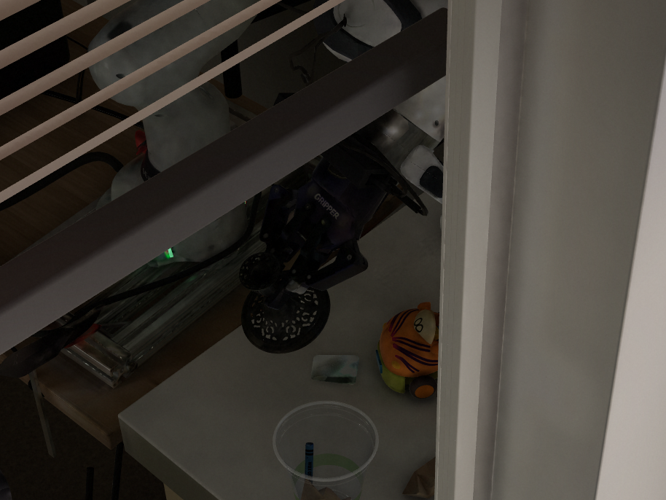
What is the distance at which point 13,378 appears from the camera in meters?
2.934

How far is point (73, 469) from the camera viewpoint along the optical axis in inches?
108.29

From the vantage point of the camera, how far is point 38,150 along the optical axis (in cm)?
212.4

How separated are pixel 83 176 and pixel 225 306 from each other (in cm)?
35.9

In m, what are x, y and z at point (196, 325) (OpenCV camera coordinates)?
(-0.184, 0.102, 1.853)

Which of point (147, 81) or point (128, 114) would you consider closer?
point (147, 81)

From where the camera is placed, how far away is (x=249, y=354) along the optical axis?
4.932 feet

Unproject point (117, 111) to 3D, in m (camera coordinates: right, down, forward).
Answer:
(-0.343, -0.220, 2.192)

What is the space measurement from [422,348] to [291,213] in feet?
1.886

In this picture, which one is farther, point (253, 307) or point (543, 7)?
point (253, 307)

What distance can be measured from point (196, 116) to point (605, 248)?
1.029 m

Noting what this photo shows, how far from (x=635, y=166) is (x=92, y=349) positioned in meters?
1.184

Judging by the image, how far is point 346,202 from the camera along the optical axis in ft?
4.312

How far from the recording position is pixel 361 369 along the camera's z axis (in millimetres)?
1483

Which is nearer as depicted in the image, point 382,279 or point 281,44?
point 382,279

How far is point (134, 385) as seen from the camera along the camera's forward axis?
1.777 m

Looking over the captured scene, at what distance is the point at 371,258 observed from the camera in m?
1.609
